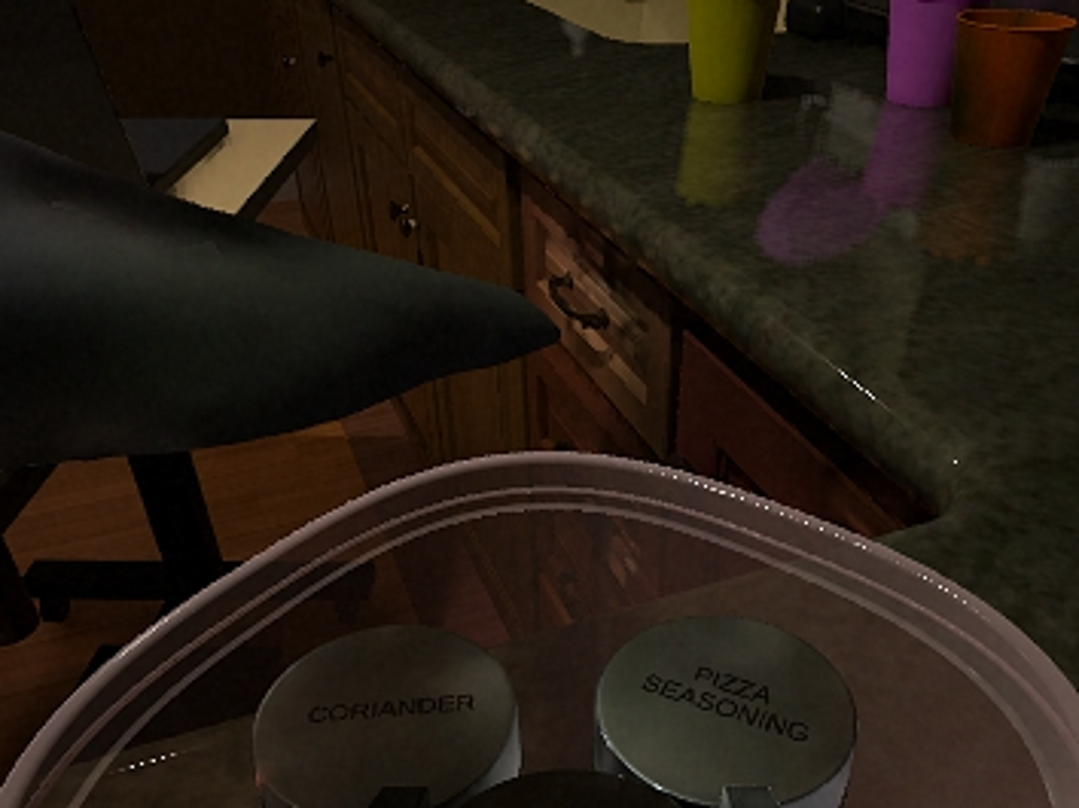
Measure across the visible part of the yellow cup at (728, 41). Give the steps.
Physical size ~ 7.0 cm
Endpoints: (688, 41), (773, 41)
Size in the image = 773 - 688 = 85 px
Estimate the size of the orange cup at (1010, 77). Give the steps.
Physical size ~ 10.7 cm
Endpoints: (1003, 148), (1017, 9)
Size in the image = sqrt((1017 - 1003)**2 + (148 - 9)**2) = 140 px
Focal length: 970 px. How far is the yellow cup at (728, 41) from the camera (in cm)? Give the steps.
Depth = focal length * physical size / size in the image = 970 * 7.0 / 85 = 79.9 cm
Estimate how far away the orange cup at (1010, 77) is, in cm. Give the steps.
Depth = focal length * physical size / size in the image = 970 * 10.7 / 140 = 74.1 cm
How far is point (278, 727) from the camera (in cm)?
15.9
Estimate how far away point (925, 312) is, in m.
0.497
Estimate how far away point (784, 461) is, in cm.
53.7
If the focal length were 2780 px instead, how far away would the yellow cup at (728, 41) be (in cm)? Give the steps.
Depth = focal length * physical size / size in the image = 2780 * 7.0 / 85 = 228.9 cm
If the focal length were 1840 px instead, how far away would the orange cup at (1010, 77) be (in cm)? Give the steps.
Depth = focal length * physical size / size in the image = 1840 * 10.7 / 140 = 140.6 cm
